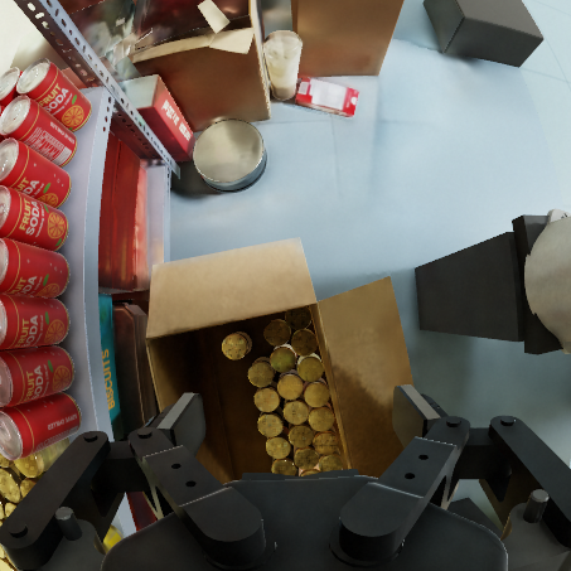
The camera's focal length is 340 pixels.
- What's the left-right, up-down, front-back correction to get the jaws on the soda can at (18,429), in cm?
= left 27.3 / down 9.0 / forward 7.9
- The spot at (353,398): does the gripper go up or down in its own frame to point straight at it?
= down
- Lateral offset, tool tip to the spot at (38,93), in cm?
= left 30.4
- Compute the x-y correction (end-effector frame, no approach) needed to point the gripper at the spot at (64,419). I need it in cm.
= left 26.7 / down 11.0
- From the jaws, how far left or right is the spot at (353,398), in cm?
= right 8.5
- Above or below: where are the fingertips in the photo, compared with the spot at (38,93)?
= below
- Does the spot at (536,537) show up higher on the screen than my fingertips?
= no
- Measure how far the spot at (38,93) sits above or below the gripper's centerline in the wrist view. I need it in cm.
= up 27.1
